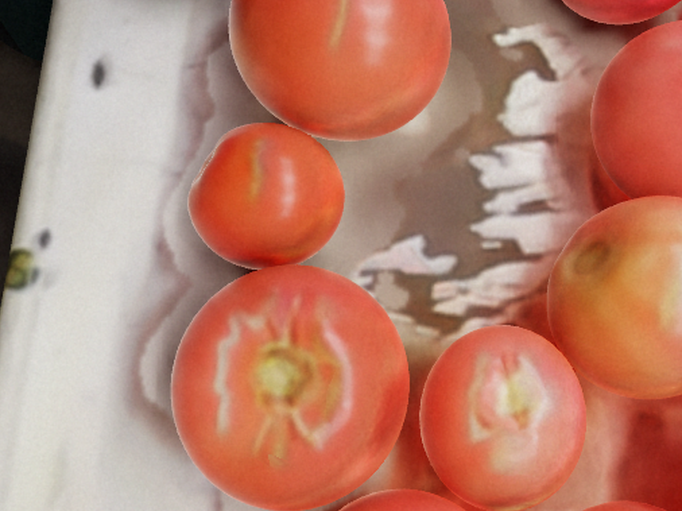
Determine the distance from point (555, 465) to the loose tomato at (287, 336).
10.3cm
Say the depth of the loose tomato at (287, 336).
21.8cm
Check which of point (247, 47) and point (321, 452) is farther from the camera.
point (247, 47)
